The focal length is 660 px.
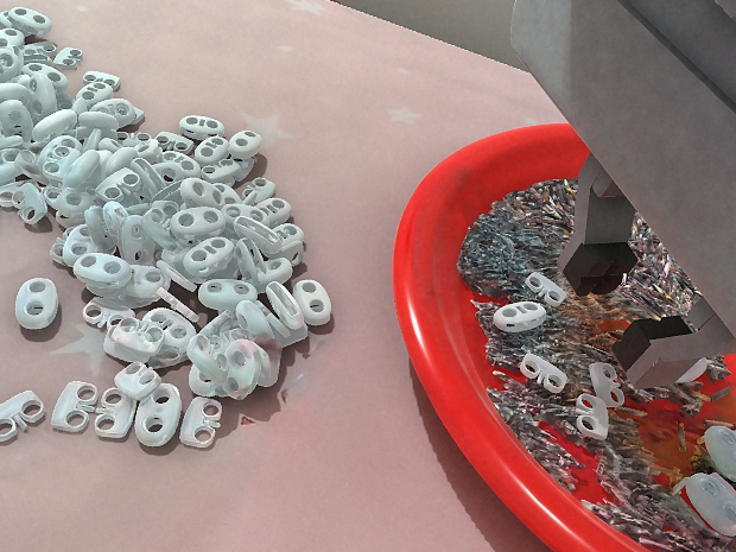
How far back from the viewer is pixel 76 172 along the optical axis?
0.265m

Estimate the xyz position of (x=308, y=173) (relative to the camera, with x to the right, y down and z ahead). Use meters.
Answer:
(-0.030, -0.051, 0.327)

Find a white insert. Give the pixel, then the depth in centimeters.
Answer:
(6,413), 20.7 centimeters

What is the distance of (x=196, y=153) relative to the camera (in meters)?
0.308

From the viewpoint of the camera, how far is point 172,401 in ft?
0.713

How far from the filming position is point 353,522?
0.694ft

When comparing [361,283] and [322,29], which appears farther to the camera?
[322,29]

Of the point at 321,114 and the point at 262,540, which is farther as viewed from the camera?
the point at 321,114

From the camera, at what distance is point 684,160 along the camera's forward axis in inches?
6.75

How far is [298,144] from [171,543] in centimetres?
21.0

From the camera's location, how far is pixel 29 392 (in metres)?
0.214

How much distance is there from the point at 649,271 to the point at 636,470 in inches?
4.42

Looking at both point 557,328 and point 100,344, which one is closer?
point 100,344

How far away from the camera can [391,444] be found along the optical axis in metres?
0.234

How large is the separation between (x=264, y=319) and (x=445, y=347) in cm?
6.5

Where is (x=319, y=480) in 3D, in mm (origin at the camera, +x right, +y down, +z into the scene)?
(-16, 68, 218)

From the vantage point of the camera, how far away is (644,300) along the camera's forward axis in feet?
1.011

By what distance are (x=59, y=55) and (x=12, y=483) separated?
0.787 ft
